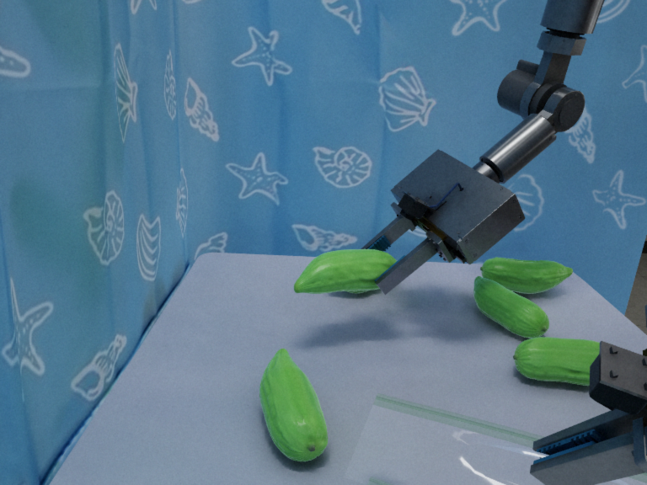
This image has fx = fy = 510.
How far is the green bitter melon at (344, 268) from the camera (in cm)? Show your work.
Real span ≈ 4.8 cm
Opposite edges: (343, 250), (346, 291)
Span in pixels = √((346 − 343)² + (291 − 250)²) = 41 px
Distance from the camera = focal length × real span / span in pixels = 510 × 4.8 / 41 = 59.7 cm
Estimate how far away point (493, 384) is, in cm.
57.2
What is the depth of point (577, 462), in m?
0.297
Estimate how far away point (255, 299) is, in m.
0.743
